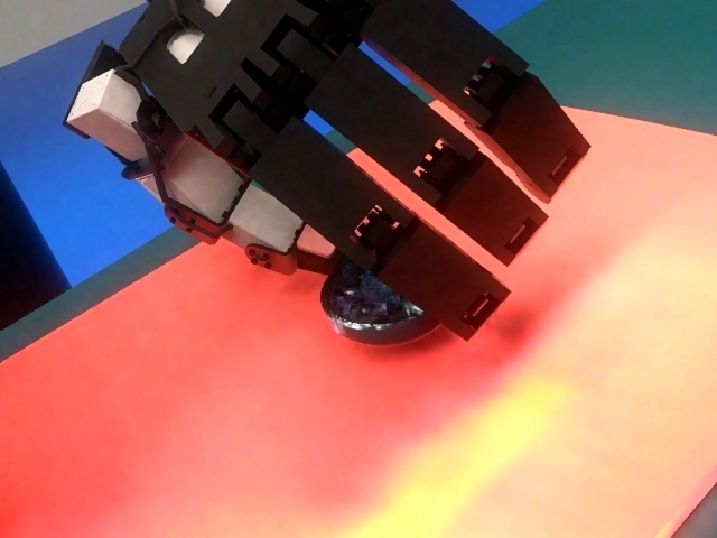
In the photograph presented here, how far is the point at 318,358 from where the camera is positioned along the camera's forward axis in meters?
0.399

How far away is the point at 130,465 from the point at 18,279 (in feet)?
0.776

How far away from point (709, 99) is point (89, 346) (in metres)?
0.427

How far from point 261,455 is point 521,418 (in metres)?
0.117

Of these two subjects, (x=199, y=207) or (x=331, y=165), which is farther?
(x=199, y=207)

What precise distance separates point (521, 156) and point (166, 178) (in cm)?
18.2

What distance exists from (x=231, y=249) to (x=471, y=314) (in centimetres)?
22.1

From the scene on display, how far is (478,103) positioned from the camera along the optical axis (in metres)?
0.288

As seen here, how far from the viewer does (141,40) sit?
1.280 feet

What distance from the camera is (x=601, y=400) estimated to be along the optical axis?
13.08 inches

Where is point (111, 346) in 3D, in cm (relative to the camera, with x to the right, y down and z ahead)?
(-14.2, 4.5, 45.1)

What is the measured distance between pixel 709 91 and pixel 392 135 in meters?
0.338

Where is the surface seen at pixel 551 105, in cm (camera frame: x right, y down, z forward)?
(7.6, -6.4, 30.7)

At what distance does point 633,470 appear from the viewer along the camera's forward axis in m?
0.301

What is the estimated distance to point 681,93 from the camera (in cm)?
53.8

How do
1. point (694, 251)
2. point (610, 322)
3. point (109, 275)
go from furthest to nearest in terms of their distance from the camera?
point (109, 275)
point (694, 251)
point (610, 322)

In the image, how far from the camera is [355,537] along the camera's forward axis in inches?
12.07

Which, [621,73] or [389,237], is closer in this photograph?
[389,237]

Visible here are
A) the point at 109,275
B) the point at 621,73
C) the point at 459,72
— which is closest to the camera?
the point at 459,72

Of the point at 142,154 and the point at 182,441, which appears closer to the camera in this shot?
the point at 182,441

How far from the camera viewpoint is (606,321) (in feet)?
1.215

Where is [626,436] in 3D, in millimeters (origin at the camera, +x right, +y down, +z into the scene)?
(108, 67, 314)

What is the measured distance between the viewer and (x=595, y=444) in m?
0.315
